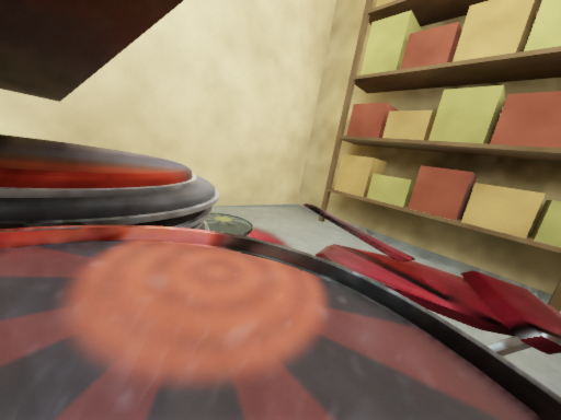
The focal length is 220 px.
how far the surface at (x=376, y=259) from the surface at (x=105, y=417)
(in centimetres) 67.7
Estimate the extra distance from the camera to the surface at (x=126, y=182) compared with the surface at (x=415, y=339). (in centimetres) 5.2
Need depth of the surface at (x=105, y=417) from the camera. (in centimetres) 4.5
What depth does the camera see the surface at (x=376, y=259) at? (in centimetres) 63.9
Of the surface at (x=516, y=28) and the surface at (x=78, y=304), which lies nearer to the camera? surface at (x=78, y=304)
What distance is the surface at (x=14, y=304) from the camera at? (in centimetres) 6.5
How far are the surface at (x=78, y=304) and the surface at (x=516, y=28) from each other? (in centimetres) 205.3
